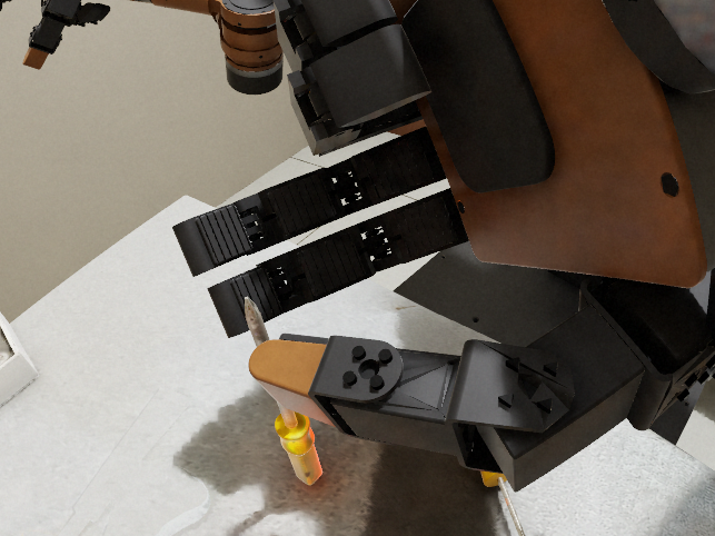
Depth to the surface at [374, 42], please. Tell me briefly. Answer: 0.15m from the camera.
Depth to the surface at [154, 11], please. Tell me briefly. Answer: 1.40m from the camera.
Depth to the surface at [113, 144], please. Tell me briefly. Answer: 1.47m from the camera.
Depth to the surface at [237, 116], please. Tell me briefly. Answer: 1.83m from the camera.
